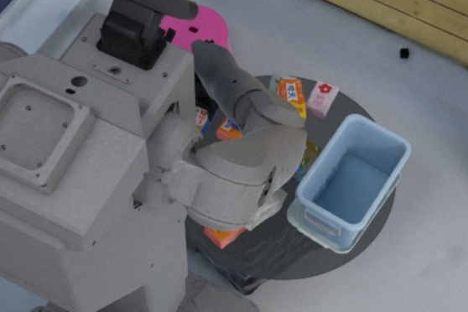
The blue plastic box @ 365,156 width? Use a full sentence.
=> The true width of the blue plastic box @ 365,156 is 0.6 ft.
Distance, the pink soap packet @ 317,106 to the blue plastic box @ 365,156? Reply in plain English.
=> Straight-line distance, the pink soap packet @ 317,106 to the blue plastic box @ 365,156: 0.7 ft.
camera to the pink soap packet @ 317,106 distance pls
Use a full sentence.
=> Looking through the camera, the pink soap packet @ 317,106 is about 8.0 ft away.
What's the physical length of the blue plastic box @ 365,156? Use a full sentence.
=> The span of the blue plastic box @ 365,156 along its longest direction is 1.0 ft.
